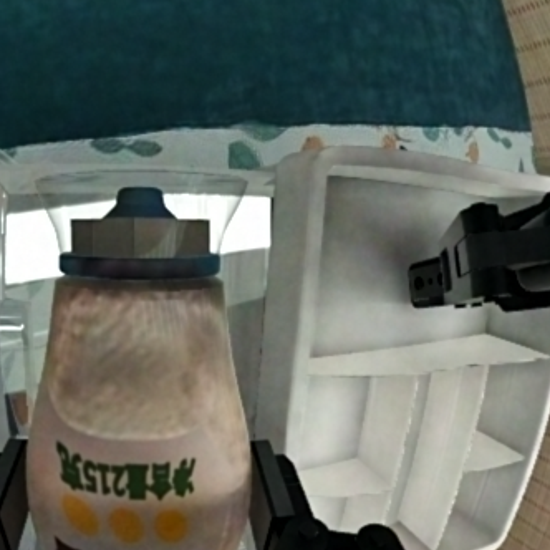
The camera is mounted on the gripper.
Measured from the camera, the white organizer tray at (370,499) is 21 centimeters away.
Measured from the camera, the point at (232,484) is 12 centimeters away.
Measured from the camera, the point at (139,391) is 10 centimeters away.
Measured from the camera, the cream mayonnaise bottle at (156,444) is 10 centimeters away.
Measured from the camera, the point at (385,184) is 21 centimeters away.
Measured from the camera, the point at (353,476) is 20 centimeters away.
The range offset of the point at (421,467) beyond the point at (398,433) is 4 centimeters.
